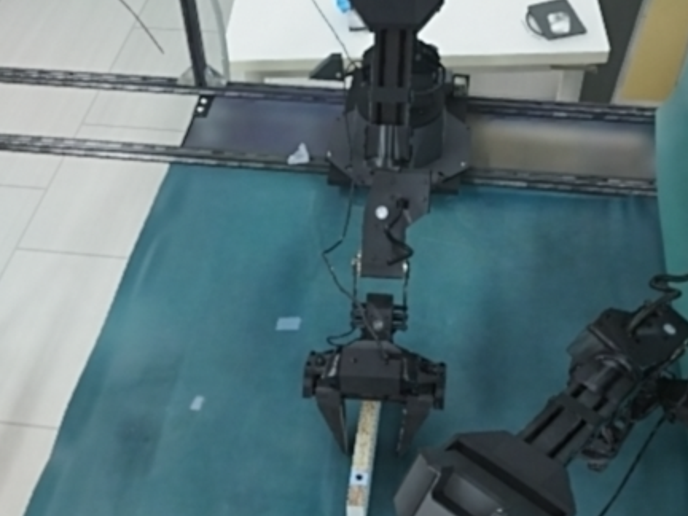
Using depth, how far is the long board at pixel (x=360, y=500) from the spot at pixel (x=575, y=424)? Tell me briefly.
I get 28.9 cm.
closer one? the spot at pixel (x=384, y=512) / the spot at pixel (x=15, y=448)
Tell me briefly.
Closer: the spot at pixel (x=384, y=512)
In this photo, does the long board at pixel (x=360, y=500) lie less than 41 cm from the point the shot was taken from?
No
